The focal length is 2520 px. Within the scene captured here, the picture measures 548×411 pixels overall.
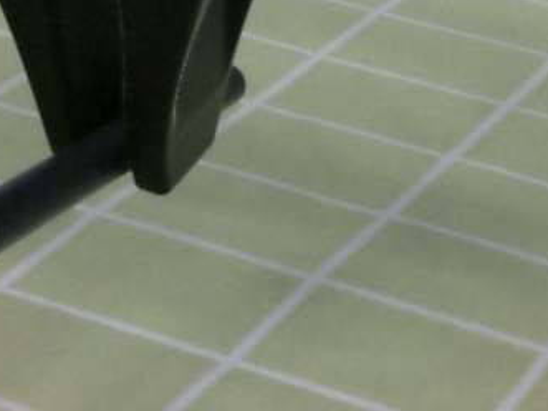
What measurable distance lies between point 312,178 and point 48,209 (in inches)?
5.54

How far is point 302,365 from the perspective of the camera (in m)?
0.450

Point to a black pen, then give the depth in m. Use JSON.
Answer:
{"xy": [95, 164], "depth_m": 0.410}

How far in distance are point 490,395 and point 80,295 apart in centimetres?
7.7

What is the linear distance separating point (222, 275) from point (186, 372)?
1.63 inches

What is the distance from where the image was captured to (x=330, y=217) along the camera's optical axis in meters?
0.512

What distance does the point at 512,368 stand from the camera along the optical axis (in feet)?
1.509

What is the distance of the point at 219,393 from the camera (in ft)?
1.427

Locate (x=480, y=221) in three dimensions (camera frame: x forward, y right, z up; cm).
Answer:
(51.9, 4.2, -0.3)

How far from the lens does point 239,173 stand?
1.728ft

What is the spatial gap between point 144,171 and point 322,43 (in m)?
0.193

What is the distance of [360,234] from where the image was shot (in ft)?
1.659

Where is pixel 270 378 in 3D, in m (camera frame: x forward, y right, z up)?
(0.444, -0.001, -0.030)

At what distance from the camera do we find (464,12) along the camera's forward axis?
0.642 metres

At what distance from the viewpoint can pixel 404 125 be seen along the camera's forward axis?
1.854 feet
